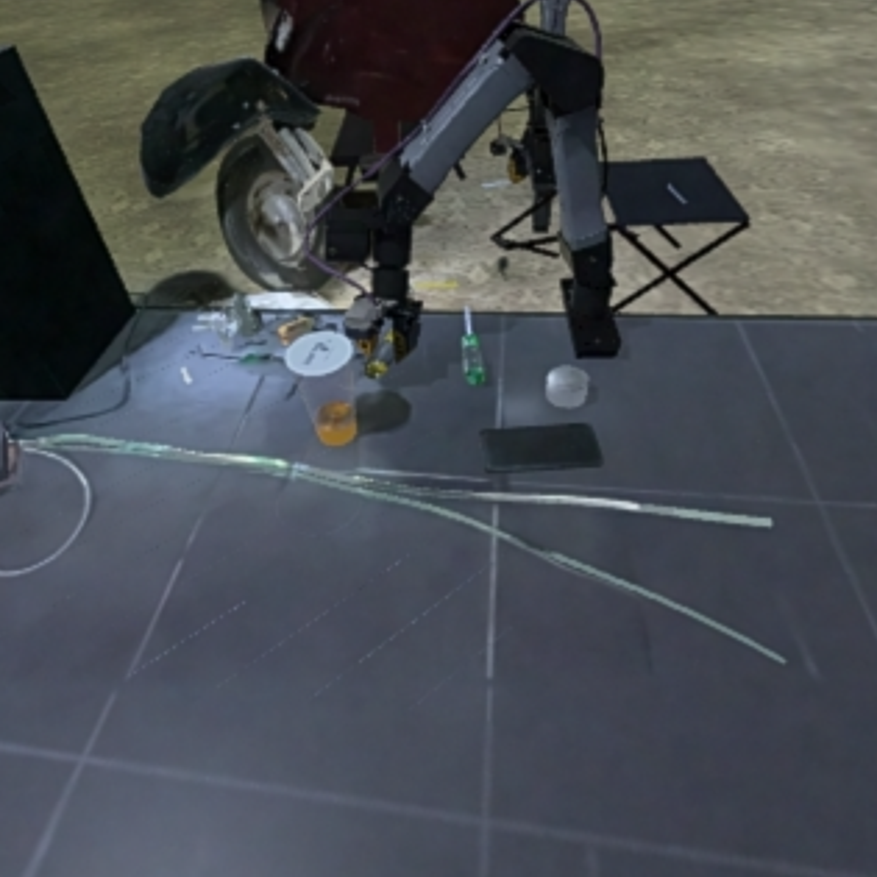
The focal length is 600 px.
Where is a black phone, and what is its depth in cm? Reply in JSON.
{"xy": [563, 446], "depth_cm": 81.1}
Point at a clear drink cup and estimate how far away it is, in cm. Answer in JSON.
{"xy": [318, 382], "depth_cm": 76.7}
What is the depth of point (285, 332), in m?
1.023
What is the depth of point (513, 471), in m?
0.795
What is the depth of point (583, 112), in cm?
74.0
